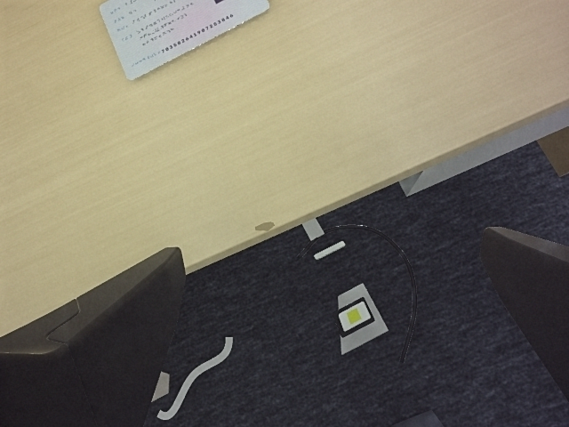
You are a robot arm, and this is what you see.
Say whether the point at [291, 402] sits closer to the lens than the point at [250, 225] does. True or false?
False.
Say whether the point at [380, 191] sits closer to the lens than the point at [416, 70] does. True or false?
False.
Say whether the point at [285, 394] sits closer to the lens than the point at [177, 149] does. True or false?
False.
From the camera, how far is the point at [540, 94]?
Roughly 179 millimetres.
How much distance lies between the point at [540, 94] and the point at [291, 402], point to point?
Straight line: 812 millimetres.
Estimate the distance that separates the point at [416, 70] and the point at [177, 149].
roughly 125 millimetres
